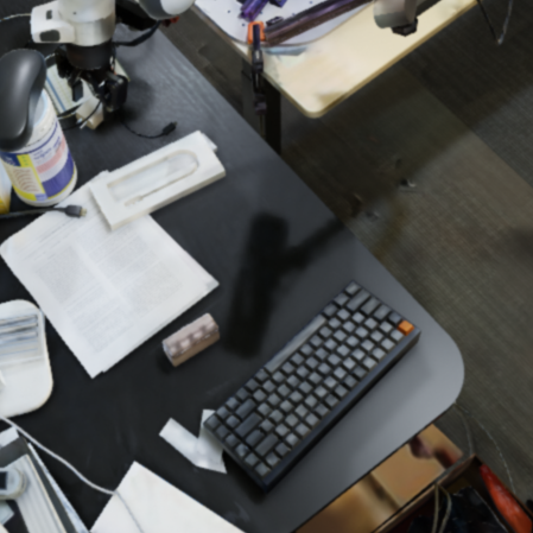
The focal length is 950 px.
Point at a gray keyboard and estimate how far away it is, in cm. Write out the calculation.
Location: (299, 418)
Endpoints: (233, 459), (388, 305)
Size in pixels = √((388 - 233)² + (459 - 305)²) = 218 px
Real size ≈ 30.6 cm
Depth = focal length × real size / size in pixels = 950 × 30.6 / 218 = 133.3 cm
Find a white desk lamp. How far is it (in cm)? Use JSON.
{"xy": [33, 381], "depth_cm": 137.8}
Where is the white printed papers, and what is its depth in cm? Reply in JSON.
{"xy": [74, 275], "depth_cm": 147.0}
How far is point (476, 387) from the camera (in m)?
2.035
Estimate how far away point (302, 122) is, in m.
2.444
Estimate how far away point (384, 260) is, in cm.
221.5
